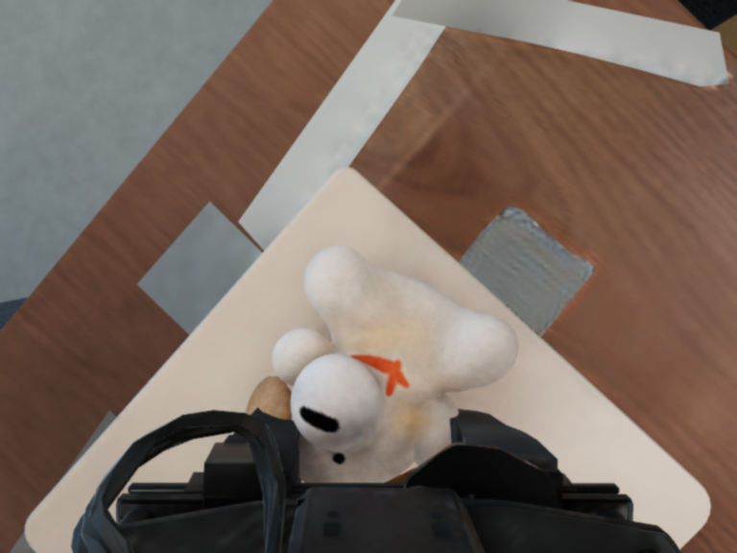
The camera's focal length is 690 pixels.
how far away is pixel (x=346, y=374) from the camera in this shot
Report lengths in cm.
15.1 cm
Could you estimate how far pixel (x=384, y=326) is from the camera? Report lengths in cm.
16.1 cm
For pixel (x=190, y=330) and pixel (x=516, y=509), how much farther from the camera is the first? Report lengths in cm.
18.9 cm
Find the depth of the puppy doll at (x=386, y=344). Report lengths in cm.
16.1 cm
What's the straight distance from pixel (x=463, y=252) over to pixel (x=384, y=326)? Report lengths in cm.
14.8 cm
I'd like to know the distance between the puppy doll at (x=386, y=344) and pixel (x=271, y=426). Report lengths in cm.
3.3 cm
